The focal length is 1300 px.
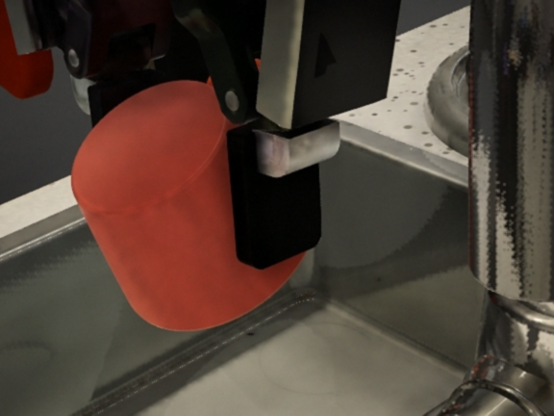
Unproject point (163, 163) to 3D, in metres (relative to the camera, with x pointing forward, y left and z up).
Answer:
(0.318, 0.028, 0.011)

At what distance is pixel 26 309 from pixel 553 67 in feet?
1.027

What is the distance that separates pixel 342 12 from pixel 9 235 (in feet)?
0.673

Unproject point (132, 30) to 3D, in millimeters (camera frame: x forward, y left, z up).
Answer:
(354, 39, 48)

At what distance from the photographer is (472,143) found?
0.539 ft

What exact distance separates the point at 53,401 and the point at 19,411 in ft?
0.044

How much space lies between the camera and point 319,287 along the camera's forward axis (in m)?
0.520

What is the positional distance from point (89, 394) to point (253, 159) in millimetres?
185

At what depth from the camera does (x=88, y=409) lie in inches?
18.29

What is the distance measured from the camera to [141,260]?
12.65 inches

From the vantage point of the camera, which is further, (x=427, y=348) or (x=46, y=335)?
(x=427, y=348)

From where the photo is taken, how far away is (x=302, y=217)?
324 mm

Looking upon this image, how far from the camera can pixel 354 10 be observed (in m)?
0.277

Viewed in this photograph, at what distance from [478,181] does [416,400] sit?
303mm

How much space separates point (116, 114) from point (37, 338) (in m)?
0.131

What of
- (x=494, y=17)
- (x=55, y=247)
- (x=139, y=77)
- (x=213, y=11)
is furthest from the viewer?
(x=55, y=247)

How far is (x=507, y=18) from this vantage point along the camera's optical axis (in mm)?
152

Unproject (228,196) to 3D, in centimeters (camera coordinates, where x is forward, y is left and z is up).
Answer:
(31.6, 1.2, 0.3)

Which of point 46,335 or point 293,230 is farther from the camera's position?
point 46,335

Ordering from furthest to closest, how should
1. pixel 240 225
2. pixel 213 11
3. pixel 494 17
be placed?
pixel 240 225 → pixel 213 11 → pixel 494 17

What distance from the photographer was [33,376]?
44.6 centimetres

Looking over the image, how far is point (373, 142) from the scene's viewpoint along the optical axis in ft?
1.586
